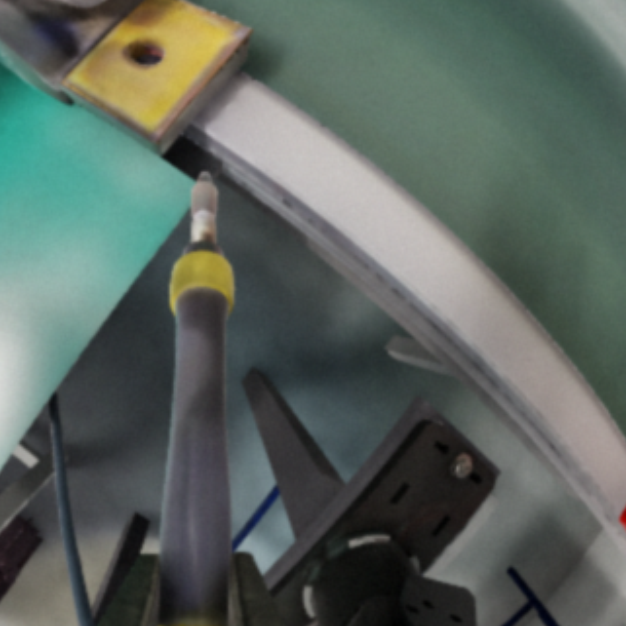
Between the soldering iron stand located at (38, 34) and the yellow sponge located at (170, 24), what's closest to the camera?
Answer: The soldering iron stand
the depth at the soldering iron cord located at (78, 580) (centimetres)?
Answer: 14.3 centimetres
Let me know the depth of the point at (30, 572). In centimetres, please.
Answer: 87.0 centimetres
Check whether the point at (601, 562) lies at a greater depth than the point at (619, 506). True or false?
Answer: True
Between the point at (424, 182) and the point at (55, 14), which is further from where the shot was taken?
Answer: The point at (424, 182)
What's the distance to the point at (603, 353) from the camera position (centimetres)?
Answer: 29.7 centimetres
